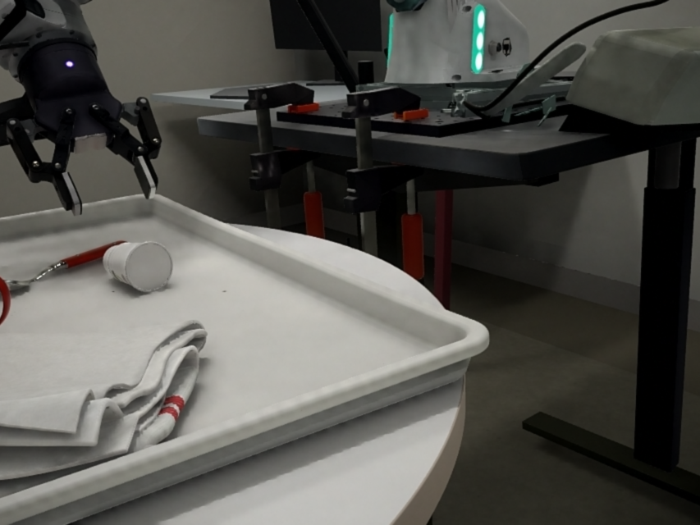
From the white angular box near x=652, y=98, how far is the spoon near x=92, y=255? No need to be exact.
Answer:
~23 inches
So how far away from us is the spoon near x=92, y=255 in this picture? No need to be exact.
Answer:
~32 inches
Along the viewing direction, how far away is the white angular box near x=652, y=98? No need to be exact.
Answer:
~29 inches
